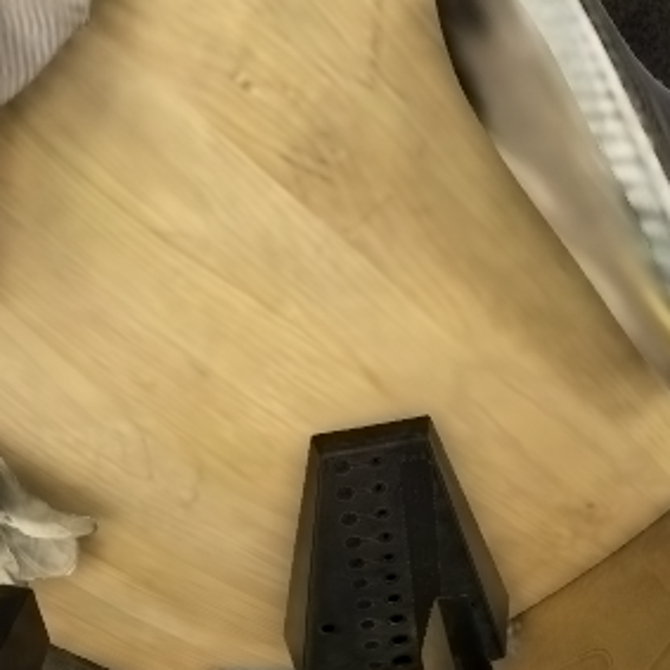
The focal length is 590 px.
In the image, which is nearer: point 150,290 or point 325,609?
point 150,290

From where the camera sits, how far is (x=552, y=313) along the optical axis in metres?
0.261

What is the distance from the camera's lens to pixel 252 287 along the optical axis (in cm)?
24.1

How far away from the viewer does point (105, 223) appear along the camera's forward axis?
0.221 meters

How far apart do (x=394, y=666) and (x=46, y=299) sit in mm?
298

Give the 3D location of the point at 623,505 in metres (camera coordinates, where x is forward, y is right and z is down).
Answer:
(0.346, 0.185, 0.119)

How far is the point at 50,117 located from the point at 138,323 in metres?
0.095

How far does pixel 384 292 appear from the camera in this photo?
0.246 meters

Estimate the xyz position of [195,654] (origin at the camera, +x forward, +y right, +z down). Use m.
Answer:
(0.404, -0.096, 0.251)

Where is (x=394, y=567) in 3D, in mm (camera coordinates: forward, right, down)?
(304, 33, 126)

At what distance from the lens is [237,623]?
0.378 metres

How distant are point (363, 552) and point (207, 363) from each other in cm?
13.1

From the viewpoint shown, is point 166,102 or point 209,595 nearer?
point 166,102

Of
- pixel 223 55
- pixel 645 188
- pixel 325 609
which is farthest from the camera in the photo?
pixel 325 609

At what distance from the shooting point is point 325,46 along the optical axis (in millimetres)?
192

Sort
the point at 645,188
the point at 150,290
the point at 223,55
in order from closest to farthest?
the point at 645,188 < the point at 223,55 < the point at 150,290

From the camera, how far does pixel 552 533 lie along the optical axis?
350 mm

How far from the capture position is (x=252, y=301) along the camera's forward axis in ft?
0.801

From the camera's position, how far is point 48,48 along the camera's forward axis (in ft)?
0.515

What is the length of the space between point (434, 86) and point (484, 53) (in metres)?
0.032

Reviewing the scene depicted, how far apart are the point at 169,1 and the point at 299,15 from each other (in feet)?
0.157

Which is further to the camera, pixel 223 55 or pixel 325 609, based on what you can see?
pixel 325 609

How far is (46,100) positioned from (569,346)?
255 millimetres
